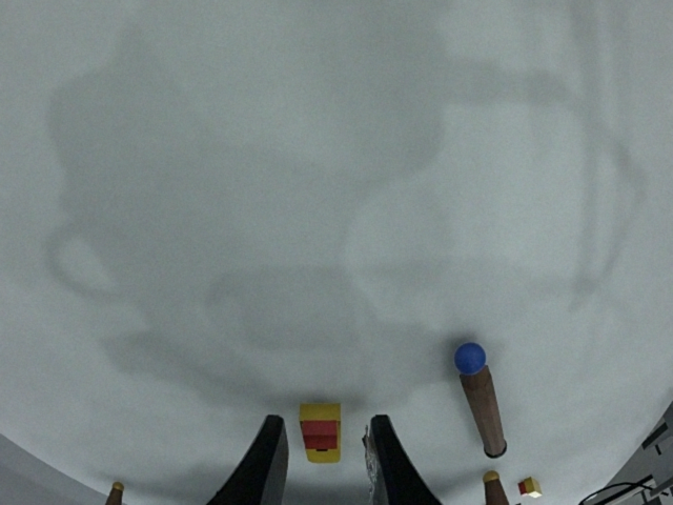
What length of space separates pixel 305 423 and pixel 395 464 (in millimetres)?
43

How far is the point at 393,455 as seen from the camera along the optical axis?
0.304ft

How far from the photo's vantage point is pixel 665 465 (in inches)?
9.72

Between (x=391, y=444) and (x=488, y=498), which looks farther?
(x=488, y=498)

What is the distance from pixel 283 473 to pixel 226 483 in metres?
0.032

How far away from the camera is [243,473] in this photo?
8.4cm

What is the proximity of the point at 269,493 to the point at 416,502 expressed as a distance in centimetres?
4.4

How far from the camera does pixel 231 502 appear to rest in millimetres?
72

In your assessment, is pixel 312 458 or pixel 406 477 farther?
pixel 312 458

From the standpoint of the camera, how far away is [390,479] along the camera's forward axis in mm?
83

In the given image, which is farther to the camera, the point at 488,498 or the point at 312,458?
the point at 488,498

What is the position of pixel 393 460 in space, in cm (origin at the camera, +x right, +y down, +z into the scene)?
(1.7, 6.2, 9.0)

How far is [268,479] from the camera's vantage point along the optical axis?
0.086 m

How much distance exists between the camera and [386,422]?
109 millimetres

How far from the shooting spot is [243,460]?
89 mm

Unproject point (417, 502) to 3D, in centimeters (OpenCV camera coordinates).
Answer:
(2.1, 6.6, 7.3)
